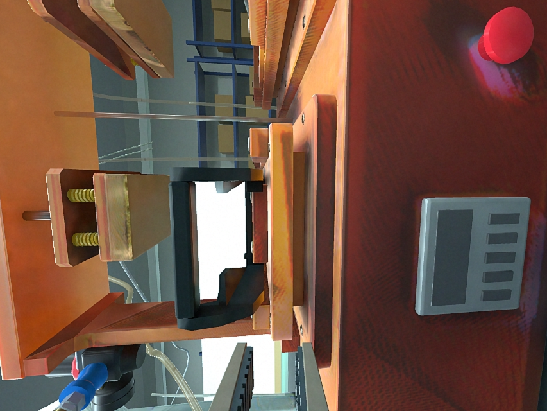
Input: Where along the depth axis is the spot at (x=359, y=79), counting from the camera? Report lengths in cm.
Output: 10 cm
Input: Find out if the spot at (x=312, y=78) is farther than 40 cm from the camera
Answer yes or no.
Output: no
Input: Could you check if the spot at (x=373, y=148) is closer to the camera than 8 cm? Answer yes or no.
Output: no
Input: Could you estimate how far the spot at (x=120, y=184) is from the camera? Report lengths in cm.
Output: 19 cm
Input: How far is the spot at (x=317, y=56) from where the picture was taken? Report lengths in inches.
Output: 6 in
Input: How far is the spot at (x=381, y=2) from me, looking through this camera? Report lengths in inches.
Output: 4 in
